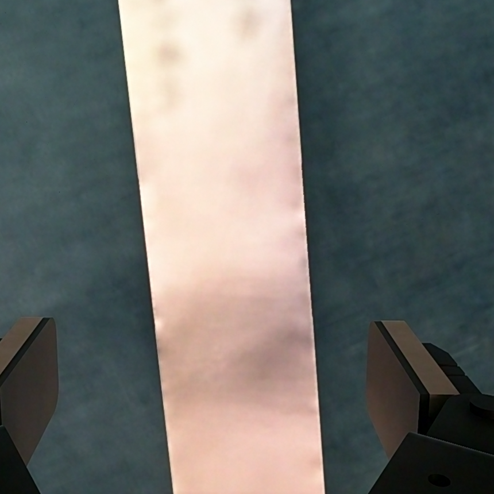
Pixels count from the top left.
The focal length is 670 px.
Input: lateral delta fingertips to the point at (329, 76)
1: 3.5 centimetres to the right
2: 3.5 centimetres to the left
Output: 1
Input: How should the jaws travel relative to themselves to get to the point at (66, 118)?
1: 4.7 centimetres to the left, 4.9 centimetres up and 6.7 centimetres forward
2: 4.7 centimetres to the left, 4.9 centimetres down and 6.7 centimetres forward
3: 4.7 centimetres to the right, 4.9 centimetres down and 6.7 centimetres forward
4: 4.7 centimetres to the right, 4.9 centimetres up and 6.7 centimetres forward
Output: 1
Input: Along the direction of approach, how far does the point at (329, 76) lie ahead of the tips?
1: 11.8 centimetres
2: 6.8 centimetres
Output: 2
